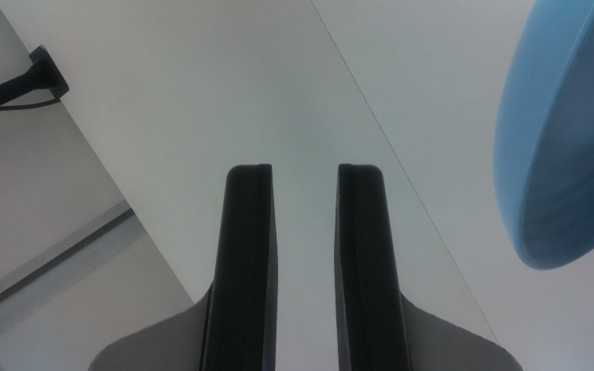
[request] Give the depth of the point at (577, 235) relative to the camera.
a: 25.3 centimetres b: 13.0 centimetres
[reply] a: 25.3 centimetres
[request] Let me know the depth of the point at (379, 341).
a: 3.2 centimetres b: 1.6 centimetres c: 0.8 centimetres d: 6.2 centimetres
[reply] d: 6.2 centimetres
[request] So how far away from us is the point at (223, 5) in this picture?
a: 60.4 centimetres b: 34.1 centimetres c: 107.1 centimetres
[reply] a: 60.4 centimetres
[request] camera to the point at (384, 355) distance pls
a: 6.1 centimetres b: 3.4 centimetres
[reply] a: 6.1 centimetres
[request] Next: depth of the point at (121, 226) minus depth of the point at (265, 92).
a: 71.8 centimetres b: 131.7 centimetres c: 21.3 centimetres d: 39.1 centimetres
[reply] d: 39.1 centimetres
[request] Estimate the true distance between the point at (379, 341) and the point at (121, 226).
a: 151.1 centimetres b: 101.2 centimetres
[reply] b: 101.2 centimetres
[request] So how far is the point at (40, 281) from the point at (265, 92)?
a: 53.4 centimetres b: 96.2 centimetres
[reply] a: 53.4 centimetres
